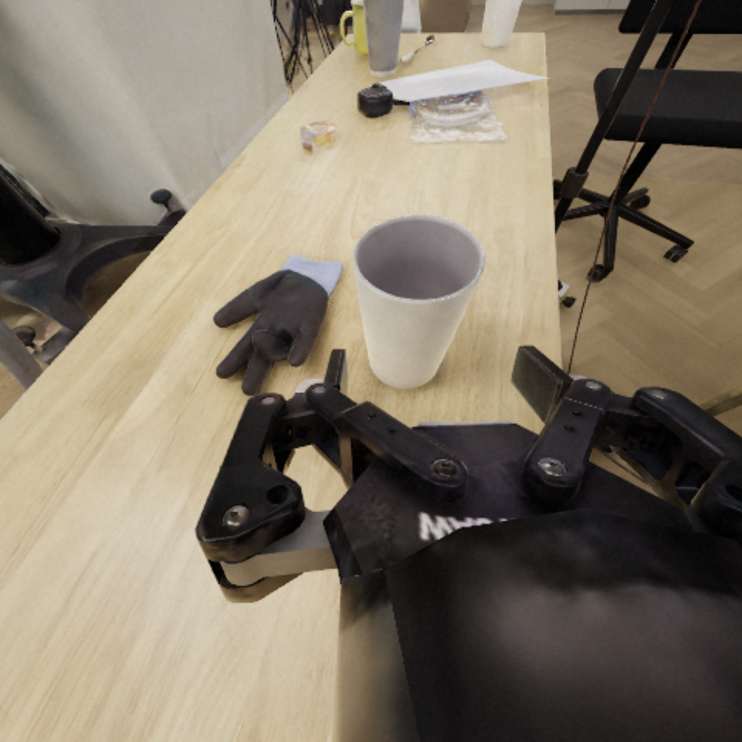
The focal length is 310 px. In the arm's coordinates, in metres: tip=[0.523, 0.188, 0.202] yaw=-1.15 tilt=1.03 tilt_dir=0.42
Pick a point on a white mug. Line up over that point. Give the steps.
White mug: at (404, 296)
Going straight down, the gripper lands at: (407, 428)
Error right in the picture ≈ 0.000 m
Error up in the picture ≈ 0.105 m
Picture right, in the arm's axes = (cos(yaw), sin(yaw)) = (cos(-1.15), sin(-1.15)) = (0.408, -0.913)
Picture up, in the arm's axes = (-sin(yaw), cos(yaw)) = (0.913, 0.408)
Move = error right × picture right + error up × picture up = 0.000 × (0.408, -0.913) + 0.105 × (0.913, 0.408) = (0.096, 0.043) m
New position = tip + move = (0.523, 0.188) + (0.096, 0.043) = (0.619, 0.231) m
Distance to move = √(0.096² + 0.043²) = 0.105 m
Lined up before the move (within 0.02 m)? 0.105 ≥ 0.02, so no
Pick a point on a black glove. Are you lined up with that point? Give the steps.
Black glove: at (280, 330)
Going straight down, the gripper lands at: (407, 428)
Error right in the picture ≈ -0.125 m
Error up in the picture ≈ 0.105 m
Picture right, in the arm's axes = (cos(yaw), sin(yaw)) = (cos(-1.15), sin(-1.15)) = (0.408, -0.913)
Picture up, in the arm's axes = (-sin(yaw), cos(yaw)) = (0.913, 0.408)
Move = error right × picture right + error up × picture up = -0.125 × (0.408, -0.913) + 0.105 × (0.913, 0.408) = (0.045, 0.157) m
New position = tip + move = (0.523, 0.188) + (0.045, 0.157) = (0.568, 0.345) m
Distance to move = √(0.045² + 0.157²) = 0.163 m
Lined up (within 0.02 m)? 0.163 ≥ 0.02, so no
